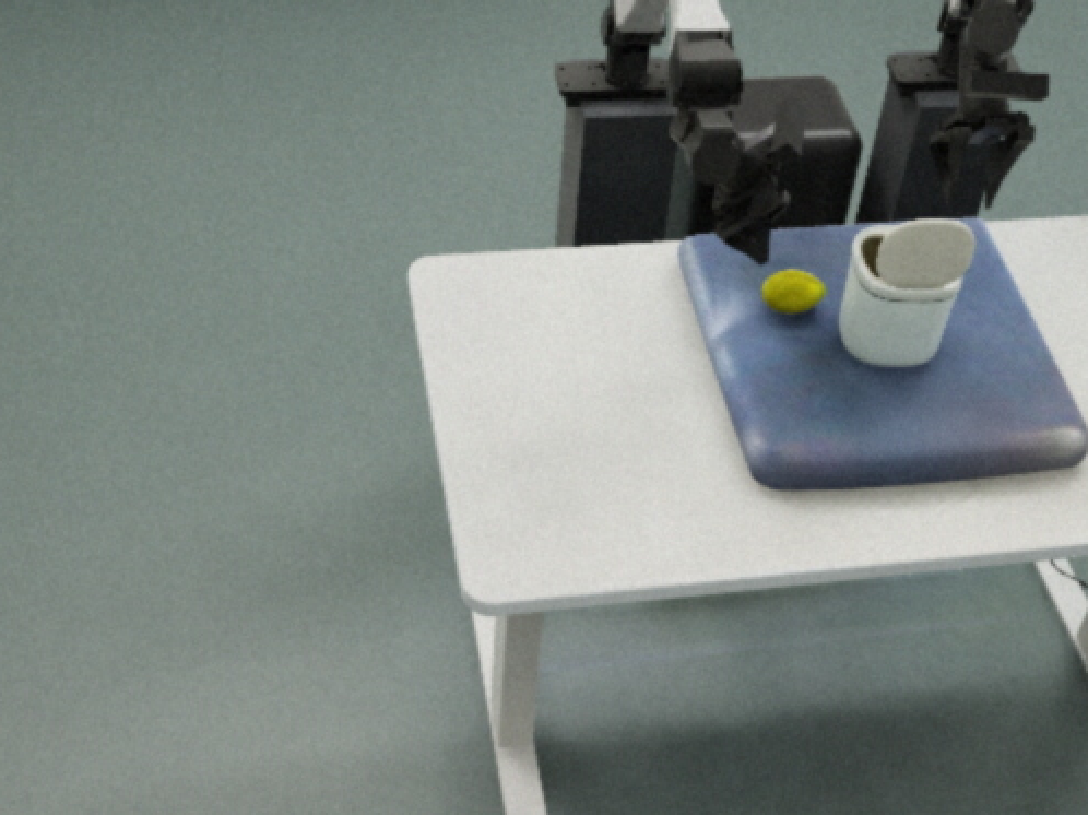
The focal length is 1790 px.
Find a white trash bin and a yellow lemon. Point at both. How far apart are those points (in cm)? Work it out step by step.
White trash bin: pixel (909, 291), depth ≈ 213.9 cm
Yellow lemon: pixel (787, 300), depth ≈ 225.3 cm
Offset across the image ≈ 13.7 cm
Depth offset = 225.3 - 213.9 = 11.4 cm
Distance = √(offset across the image² + depth offset²) = √(13.7² + 11.4²) = 17.8 cm
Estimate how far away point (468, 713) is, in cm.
273.2
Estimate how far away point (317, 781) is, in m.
2.626
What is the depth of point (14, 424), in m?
3.039
